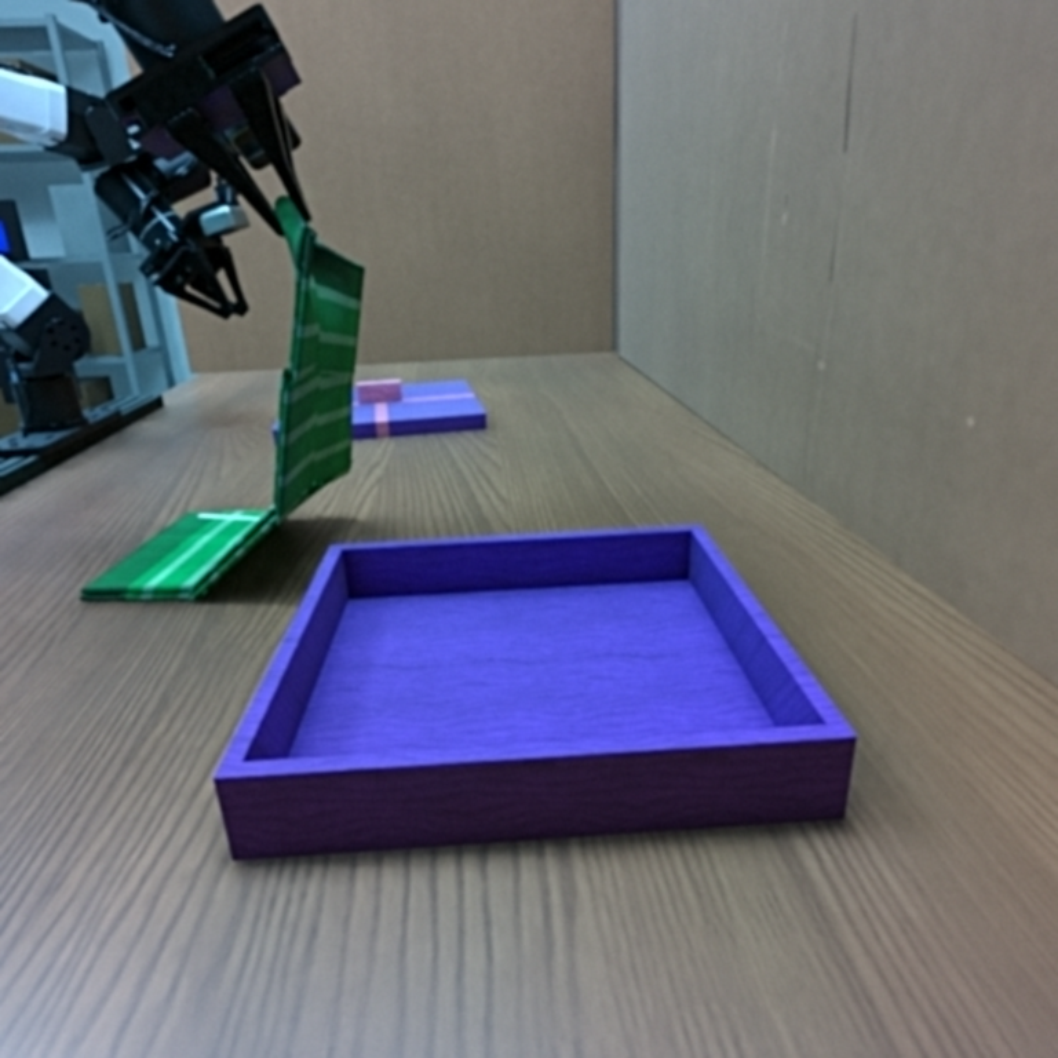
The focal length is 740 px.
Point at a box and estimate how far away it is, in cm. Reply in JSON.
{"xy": [386, 674], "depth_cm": 39.0}
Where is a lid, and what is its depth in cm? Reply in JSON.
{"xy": [420, 402], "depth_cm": 96.0}
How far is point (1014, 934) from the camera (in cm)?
24.0
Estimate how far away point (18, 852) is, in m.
0.289
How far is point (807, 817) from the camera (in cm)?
28.7
